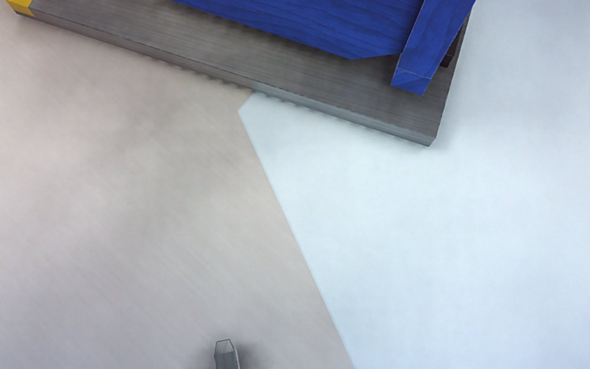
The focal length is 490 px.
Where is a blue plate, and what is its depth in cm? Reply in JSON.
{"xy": [414, 82], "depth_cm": 16.8}
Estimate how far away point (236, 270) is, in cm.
17.4
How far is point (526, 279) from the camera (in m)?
0.175
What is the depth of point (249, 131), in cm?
18.9
